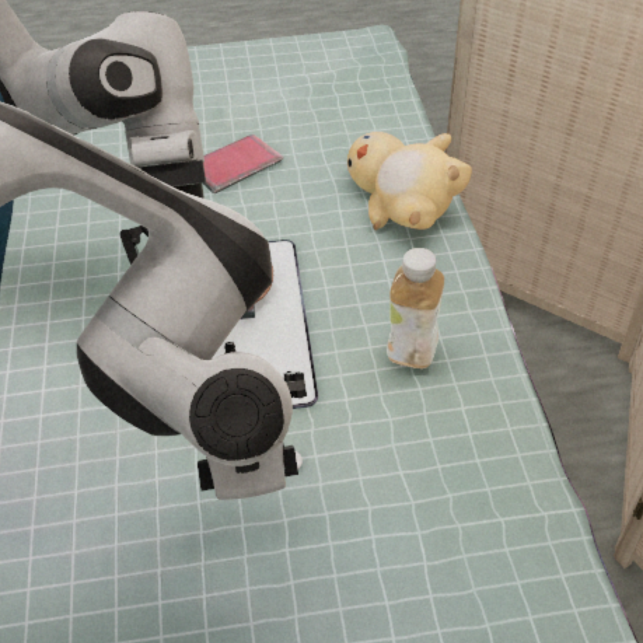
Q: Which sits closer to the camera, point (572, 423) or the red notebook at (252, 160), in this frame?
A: The red notebook at (252, 160)
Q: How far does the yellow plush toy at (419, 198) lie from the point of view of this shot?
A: 4.2 ft
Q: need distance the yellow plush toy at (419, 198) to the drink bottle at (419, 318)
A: 0.8 ft
